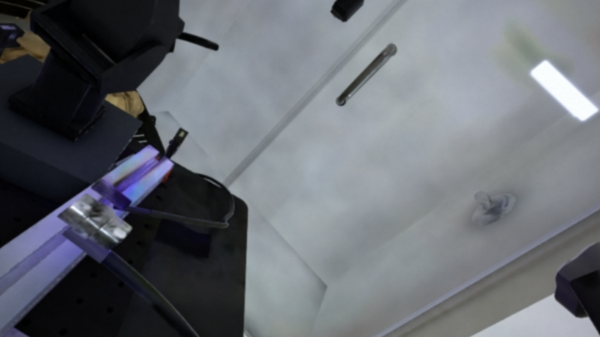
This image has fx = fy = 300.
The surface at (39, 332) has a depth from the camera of 8.7 inches.
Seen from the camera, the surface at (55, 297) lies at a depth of 9.5 inches.
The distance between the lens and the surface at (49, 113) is 10.9 inches.
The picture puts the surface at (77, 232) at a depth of 7.9 inches.
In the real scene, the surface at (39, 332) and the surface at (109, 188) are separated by 4.5 inches, point to point.
